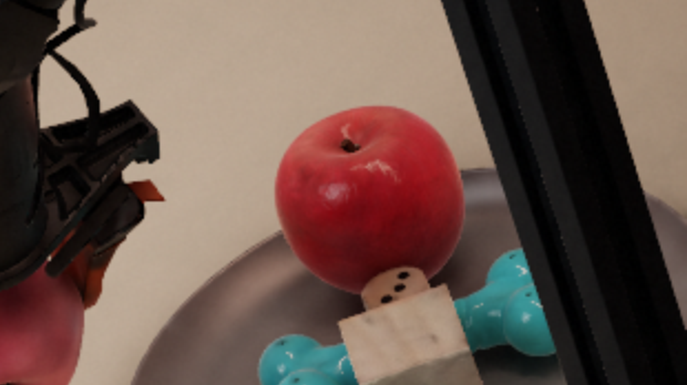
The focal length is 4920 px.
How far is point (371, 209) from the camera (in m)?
2.089
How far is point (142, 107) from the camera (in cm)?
232.4
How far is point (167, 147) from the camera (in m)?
2.290
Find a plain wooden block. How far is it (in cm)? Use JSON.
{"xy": [431, 361], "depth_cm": 200.6}
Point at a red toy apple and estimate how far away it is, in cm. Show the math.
Pixel: (337, 195)
Edge pixels: (277, 218), (460, 178)
Apparent span = sqrt((460 - 277)^2 + (218 - 178)^2) = 187 px
Physical span ≈ 8.0 cm
Distance = focal length * physical span / apparent span = 4920 * 8.0 / 187 = 210.5 cm
